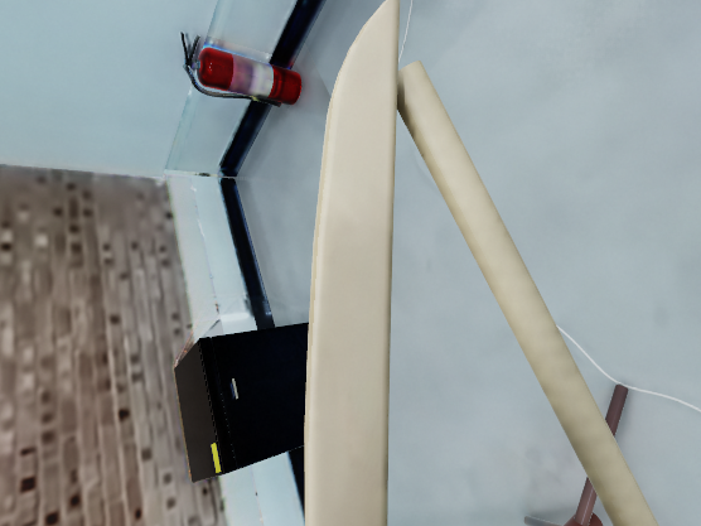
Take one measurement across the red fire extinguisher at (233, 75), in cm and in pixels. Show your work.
True size: about 46.3 cm
Edges: (184, 58), (297, 99)
Size in the image = sqrt((297 - 184)^2 + (99 - 58)^2) = 120 px
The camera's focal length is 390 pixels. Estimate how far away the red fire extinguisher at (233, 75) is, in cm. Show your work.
Depth = focal length * true size / size in the image = 390 * 46.3 / 120 = 150.5 cm
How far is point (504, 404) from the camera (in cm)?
94.3
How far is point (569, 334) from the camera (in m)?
0.824
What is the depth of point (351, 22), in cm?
137.0
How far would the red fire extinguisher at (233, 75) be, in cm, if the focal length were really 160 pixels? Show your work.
Depth = focal length * true size / size in the image = 160 * 46.3 / 120 = 61.7 cm
